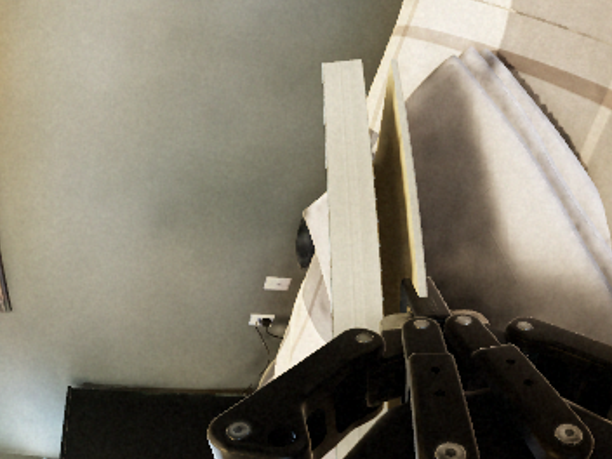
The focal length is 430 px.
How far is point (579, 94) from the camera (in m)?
0.156
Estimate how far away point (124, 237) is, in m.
1.547
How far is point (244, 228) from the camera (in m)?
1.682
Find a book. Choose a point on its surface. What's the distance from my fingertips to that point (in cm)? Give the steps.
Where the fingertips would meet: pixel (414, 297), depth: about 17.1 cm
Book: pixel (367, 286), depth: about 15.0 cm
Forward = object depth - fingertip depth = 15.0 - 17.1 = -2.1 cm
Right of the fingertips: about -2.2 cm
Down from the fingertips: about -0.5 cm
Distance = sqrt(forward^2 + right^2 + down^2) = sqrt((-2.1)^2 + (-2.2)^2 + (-0.5)^2) = 3.1 cm
